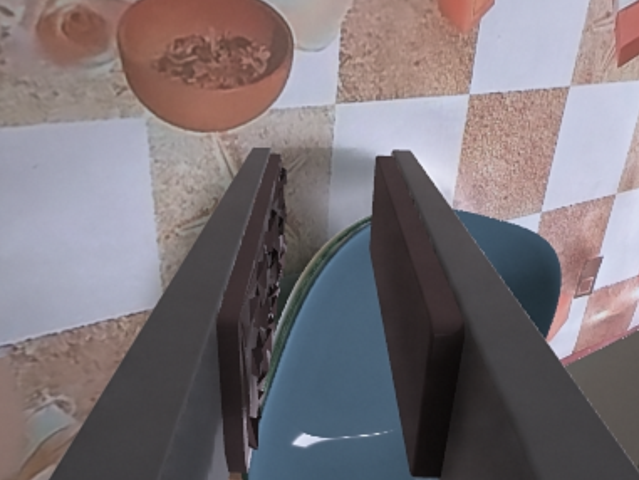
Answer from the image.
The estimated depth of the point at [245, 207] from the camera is 6.8 cm.
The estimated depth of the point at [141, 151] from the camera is 15.7 cm.
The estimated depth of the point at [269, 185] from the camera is 7.8 cm.
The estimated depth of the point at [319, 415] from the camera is 23.3 cm.
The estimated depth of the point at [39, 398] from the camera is 16.9 cm.
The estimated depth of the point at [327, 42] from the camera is 17.7 cm.
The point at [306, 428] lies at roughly 23.0 cm from the camera.
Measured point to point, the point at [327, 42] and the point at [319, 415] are 15.6 cm apart.
